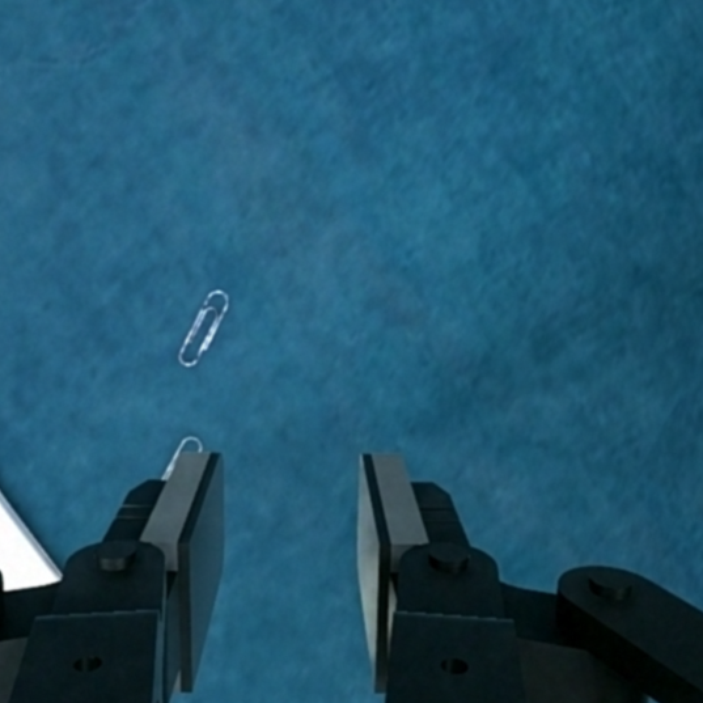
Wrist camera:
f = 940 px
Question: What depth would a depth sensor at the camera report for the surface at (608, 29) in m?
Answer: 0.298

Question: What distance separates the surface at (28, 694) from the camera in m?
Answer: 0.081

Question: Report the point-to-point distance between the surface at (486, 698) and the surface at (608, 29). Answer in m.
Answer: 0.262

